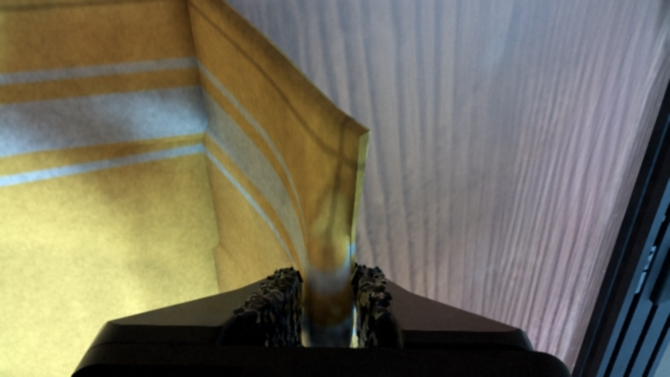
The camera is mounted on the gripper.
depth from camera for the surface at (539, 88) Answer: 12.6 inches
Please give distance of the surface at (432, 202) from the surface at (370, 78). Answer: 3.3 inches
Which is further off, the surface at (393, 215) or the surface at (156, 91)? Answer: the surface at (393, 215)
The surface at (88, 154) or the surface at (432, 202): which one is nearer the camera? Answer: the surface at (88, 154)
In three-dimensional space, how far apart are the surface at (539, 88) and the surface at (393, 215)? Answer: 3.5 inches
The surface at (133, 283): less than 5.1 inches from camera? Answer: no
